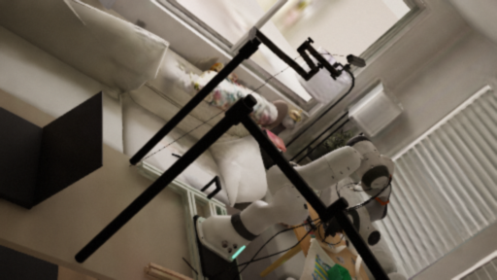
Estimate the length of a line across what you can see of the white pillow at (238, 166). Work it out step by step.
Physical span ≈ 44.3 cm
Endpoints: (232, 140), (247, 202)
Apparent span = √((247 − 232)² + (202 − 140)²) = 64 px
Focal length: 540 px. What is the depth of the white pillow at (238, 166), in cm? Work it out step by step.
Distance = focal length × physical span / apparent span = 540 × 44.3 / 64 = 373.8 cm
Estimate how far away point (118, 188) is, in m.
1.943
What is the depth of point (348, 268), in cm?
245.3
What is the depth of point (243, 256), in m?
2.899
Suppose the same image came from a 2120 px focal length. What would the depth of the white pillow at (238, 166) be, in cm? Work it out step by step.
Distance = focal length × physical span / apparent span = 2120 × 44.3 / 64 = 1467.4 cm
